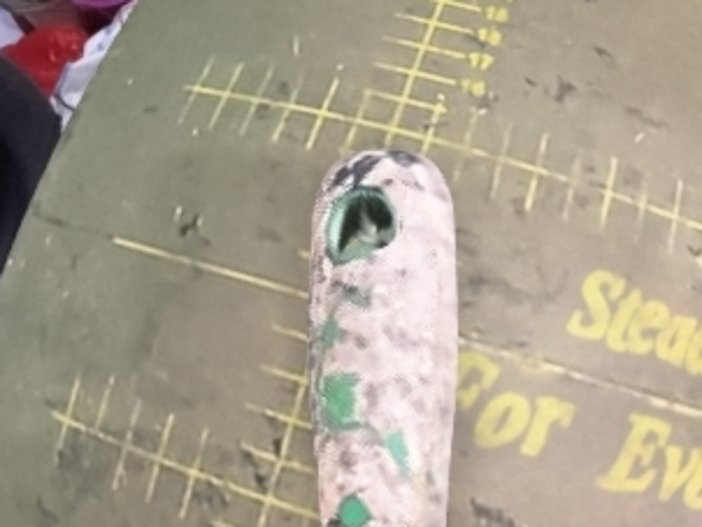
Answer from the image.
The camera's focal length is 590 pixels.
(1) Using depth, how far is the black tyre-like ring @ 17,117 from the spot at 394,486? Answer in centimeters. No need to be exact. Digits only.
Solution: 95
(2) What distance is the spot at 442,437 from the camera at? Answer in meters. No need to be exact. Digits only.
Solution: 0.11
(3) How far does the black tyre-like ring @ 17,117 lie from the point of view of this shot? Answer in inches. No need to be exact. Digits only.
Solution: 33
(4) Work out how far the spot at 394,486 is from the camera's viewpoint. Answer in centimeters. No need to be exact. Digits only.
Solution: 11
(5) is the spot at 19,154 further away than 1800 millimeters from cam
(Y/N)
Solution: N
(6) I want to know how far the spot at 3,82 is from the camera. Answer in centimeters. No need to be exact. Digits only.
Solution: 83
